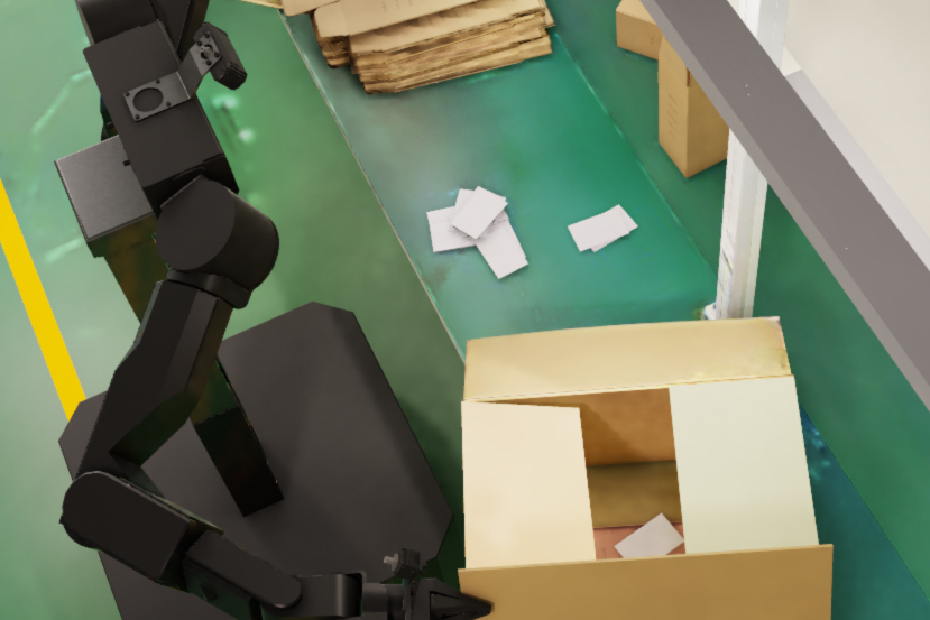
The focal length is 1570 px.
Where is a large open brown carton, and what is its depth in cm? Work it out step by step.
Pixel: (637, 428)
Endpoints: (464, 524), (812, 503)
Apparent size = √((812 − 464)² + (524 − 503)²) = 349 px
True size ≈ 44.1 cm
Depth = focal length × true size ÷ apparent size = 1570 × 44.1 ÷ 349 = 198.4 cm
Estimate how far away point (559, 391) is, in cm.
209.7
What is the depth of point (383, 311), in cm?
331.8
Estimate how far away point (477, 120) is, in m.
2.62
